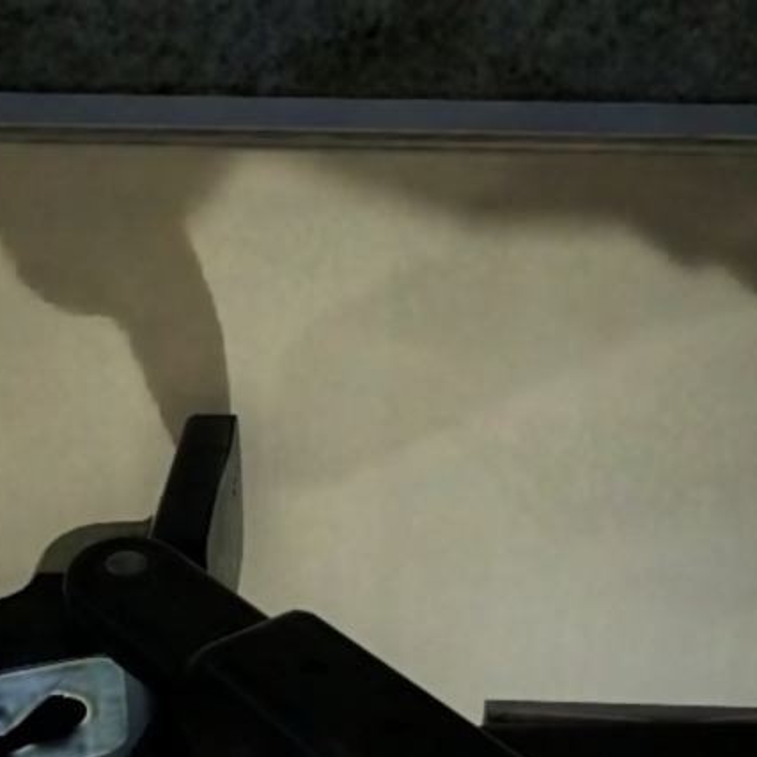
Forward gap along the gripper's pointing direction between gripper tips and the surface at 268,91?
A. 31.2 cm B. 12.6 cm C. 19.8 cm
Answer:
A
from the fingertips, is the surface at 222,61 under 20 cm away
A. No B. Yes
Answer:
A
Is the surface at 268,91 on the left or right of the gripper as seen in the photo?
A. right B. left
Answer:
B
